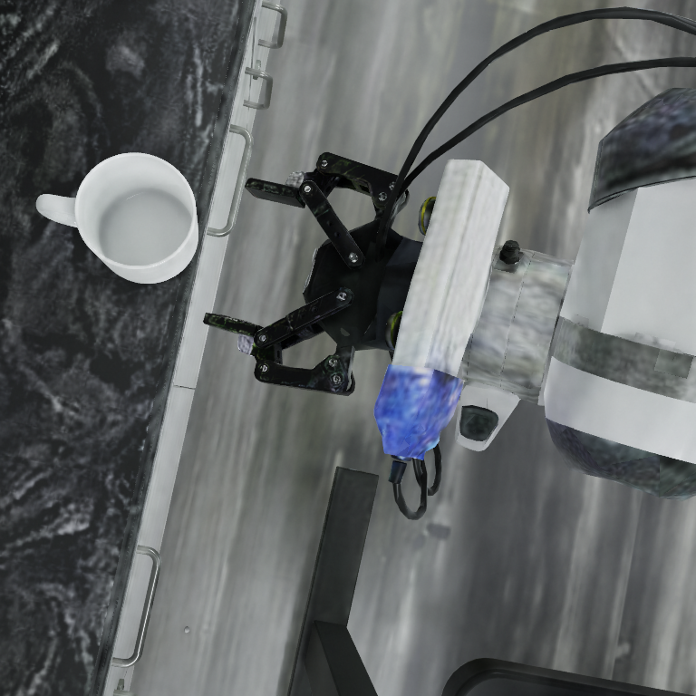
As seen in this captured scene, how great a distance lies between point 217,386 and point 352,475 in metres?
0.300

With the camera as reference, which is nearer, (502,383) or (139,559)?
(502,383)

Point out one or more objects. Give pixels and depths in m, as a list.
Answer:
- white mug (124, 214): 0.604 m

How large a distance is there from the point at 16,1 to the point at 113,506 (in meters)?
0.390

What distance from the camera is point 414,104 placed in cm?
156.6

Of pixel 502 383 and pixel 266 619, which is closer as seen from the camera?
pixel 502 383

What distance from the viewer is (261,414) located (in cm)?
148.6

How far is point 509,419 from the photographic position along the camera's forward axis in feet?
5.115

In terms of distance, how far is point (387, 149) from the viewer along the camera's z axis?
1552 mm

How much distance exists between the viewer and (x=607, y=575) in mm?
1572

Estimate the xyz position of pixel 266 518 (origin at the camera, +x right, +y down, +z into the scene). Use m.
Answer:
(-0.150, 0.316, 1.477)

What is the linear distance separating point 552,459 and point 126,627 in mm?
937

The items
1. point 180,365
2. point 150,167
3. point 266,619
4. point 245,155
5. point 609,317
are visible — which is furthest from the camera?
point 266,619

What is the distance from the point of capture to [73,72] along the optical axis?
0.611 metres

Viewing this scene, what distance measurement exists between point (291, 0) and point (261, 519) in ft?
3.251

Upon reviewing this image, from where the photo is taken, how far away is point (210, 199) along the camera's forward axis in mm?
630

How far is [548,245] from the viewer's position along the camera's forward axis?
159.2cm

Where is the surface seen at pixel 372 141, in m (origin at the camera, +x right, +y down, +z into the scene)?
(0.048, -0.400, 1.549)
